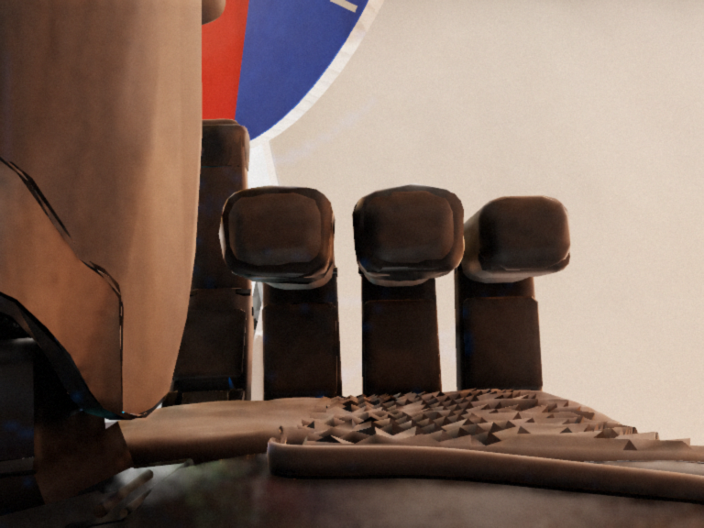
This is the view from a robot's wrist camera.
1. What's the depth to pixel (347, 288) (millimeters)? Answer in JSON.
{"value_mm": 299}
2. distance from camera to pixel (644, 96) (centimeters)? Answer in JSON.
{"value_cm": 41.7}
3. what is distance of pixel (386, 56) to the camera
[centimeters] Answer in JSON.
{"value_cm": 38.2}
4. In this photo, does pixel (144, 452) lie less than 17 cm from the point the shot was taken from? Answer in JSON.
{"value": true}
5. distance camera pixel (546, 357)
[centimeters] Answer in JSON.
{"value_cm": 30.4}
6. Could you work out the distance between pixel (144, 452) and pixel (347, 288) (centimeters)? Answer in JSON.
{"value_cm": 23.1}
